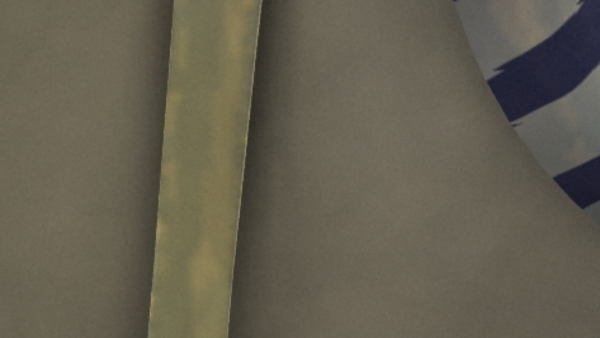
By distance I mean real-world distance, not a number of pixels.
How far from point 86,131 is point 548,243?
0.064m

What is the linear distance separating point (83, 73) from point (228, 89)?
0.021m

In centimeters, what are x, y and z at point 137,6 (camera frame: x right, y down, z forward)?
(-1.9, -1.9, 15.3)

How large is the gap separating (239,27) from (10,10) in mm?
29

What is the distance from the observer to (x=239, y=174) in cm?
15.6

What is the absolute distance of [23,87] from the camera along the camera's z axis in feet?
0.526

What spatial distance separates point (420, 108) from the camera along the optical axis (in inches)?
6.28

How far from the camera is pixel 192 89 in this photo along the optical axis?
15.0 centimetres

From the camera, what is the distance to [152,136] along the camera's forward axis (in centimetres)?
16.4

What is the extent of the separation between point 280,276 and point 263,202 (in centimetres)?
1.3

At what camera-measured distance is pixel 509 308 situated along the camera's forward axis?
0.179 meters

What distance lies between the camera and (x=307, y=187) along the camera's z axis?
168mm

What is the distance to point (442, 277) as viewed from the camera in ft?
0.579

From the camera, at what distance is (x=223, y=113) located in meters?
0.151

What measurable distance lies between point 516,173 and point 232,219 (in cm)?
3.8

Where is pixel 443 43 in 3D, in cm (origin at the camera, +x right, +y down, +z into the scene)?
(1.7, -1.5, 15.4)

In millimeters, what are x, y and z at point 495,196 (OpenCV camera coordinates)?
(26, 4, 168)
